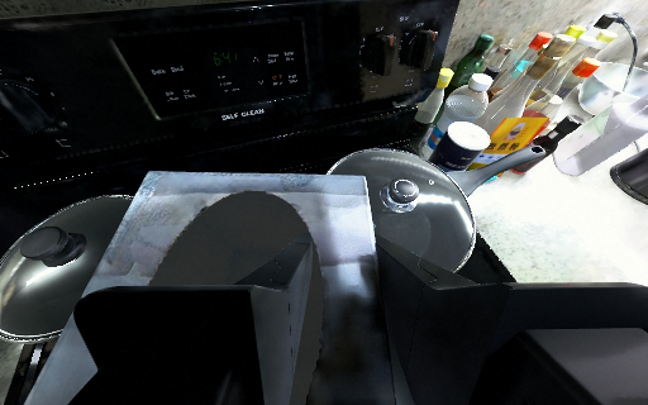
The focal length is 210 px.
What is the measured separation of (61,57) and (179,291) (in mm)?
386

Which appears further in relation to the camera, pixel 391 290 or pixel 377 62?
pixel 377 62

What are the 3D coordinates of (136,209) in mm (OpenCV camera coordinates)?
(-84, 3, 94)

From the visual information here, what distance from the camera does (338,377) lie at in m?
0.067

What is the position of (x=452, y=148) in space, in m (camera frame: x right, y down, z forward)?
(0.271, -0.114, 0.441)

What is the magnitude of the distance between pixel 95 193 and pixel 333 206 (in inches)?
20.03

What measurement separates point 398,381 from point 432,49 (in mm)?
497

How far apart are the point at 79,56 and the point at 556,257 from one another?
2.801ft

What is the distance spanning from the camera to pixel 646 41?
0.743 m

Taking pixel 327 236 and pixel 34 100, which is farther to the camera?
pixel 34 100

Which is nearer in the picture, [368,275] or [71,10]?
[368,275]

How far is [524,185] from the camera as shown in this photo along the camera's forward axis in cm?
54.9

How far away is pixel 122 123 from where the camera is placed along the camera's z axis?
29.2 centimetres

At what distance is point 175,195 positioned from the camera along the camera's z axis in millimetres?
98

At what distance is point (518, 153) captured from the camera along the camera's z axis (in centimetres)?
39.8

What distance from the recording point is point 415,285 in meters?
0.060

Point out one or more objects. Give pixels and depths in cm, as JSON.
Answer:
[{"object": "plastic bottle", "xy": [457, 106], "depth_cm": 45.2}]

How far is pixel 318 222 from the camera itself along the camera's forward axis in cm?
9.4
